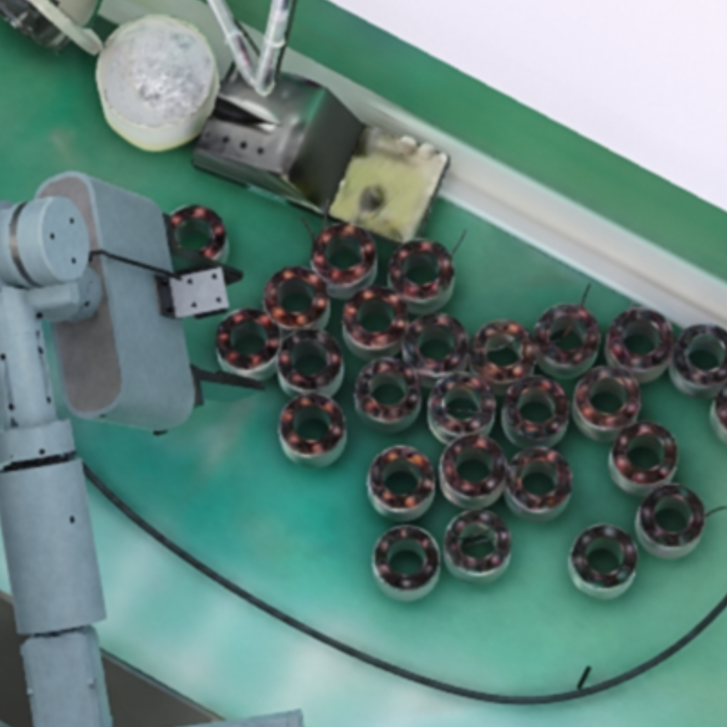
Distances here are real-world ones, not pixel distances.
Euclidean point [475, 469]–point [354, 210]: 0.2 m
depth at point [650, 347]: 2.3 m
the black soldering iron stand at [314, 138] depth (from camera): 2.2 m
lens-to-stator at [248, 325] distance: 2.2 m
